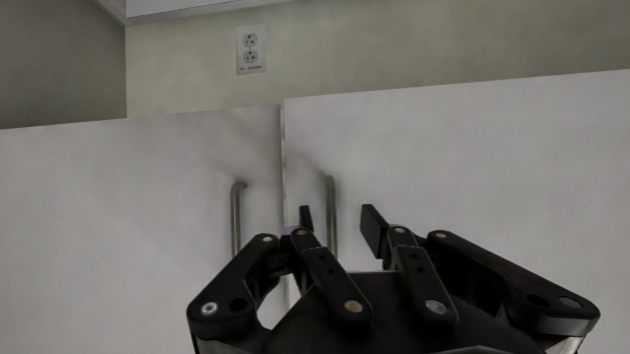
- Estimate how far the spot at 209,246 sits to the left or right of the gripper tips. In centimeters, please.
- Close to 11 centimeters to the left.
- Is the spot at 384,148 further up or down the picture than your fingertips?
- The spot at 384,148 is further up in the picture.
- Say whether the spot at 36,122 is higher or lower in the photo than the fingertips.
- The spot at 36,122 is higher in the photo.
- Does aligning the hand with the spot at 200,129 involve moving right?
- No.
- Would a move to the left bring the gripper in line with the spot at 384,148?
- No.
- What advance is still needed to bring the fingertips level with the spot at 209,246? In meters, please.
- Close to 0.04 meters.
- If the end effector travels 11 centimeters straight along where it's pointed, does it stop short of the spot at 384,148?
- No.
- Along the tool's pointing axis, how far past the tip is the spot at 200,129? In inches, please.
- Around 3 inches forward.
